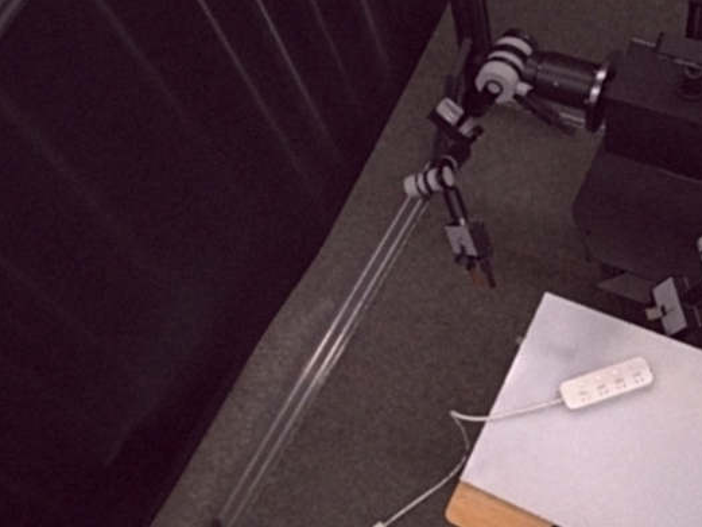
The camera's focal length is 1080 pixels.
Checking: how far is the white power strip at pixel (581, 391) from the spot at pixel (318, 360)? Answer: approximately 1.06 m
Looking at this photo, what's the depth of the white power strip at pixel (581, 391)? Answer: approximately 2.50 m
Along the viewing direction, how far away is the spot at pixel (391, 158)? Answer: approximately 3.62 m
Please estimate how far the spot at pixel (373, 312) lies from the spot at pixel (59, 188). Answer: approximately 1.33 m
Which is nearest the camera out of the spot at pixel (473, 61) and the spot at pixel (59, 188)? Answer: the spot at pixel (59, 188)
